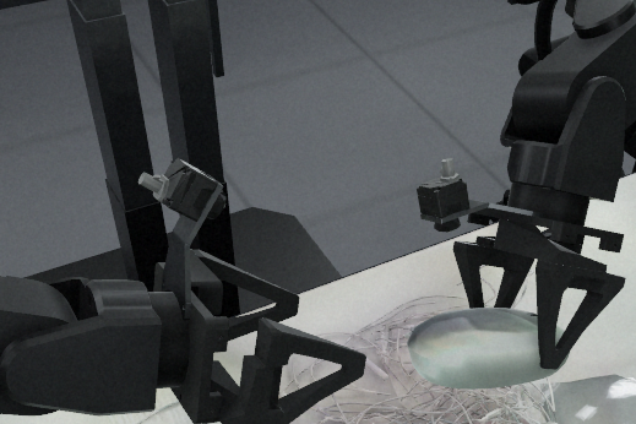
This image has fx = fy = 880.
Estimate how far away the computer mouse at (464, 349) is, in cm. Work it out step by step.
Physical span ≈ 8.9 cm
Opposite edges: (409, 353), (537, 344)
Span in the image = √((537 - 409)² + (353 - 344)²) = 128 px
Distance from the camera = focal length × physical span / span in the image = 880 × 8.9 / 128 = 61.2 cm
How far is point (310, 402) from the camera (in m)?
0.51
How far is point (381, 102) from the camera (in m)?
2.45
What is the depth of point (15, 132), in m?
2.26
